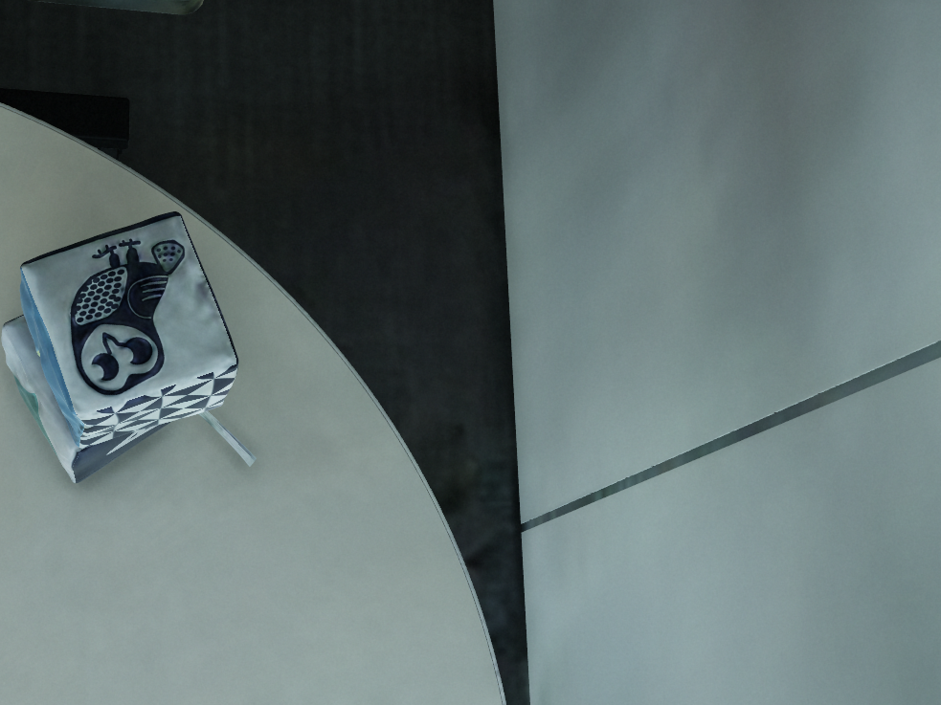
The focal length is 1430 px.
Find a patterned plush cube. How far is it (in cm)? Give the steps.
Position in the image: (114, 341)
Edge pixels: (96, 235), (161, 423)
Size in pixels = sqrt((161 - 96)^2 + (423 - 235)^2) = 199 px
Real size ≈ 10.0 cm
Depth = focal length * real size / size in pixels = 1430 * 10.0 / 199 = 71.9 cm
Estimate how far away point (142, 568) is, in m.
0.80
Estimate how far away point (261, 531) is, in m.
0.82
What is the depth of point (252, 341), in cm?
83.9
